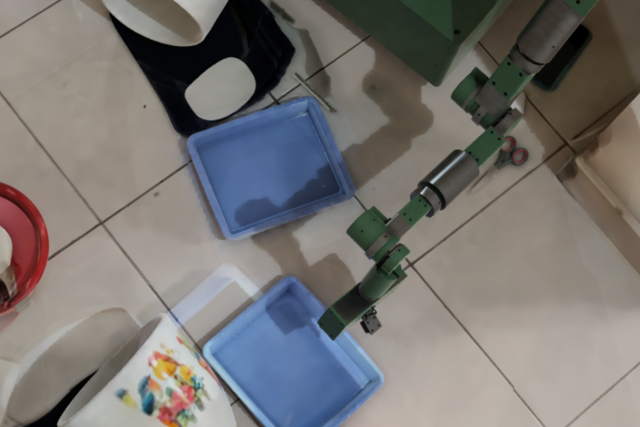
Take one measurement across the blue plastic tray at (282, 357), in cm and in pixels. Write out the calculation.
Physical size ≈ 26.3 cm
Edges: (244, 310), (343, 421)
Size in pixels = sqrt((343 - 244)^2 + (421 - 310)^2) = 149 px
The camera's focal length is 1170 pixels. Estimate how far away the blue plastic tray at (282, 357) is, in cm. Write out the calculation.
Distance = focal length * physical size / size in pixels = 1170 * 26.3 / 149 = 206.5 cm
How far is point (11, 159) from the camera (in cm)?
214.2
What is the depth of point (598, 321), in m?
2.21
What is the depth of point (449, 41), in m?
2.07
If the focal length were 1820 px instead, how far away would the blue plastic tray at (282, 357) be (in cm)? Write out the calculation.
Distance = focal length * physical size / size in pixels = 1820 * 26.3 / 149 = 321.2 cm
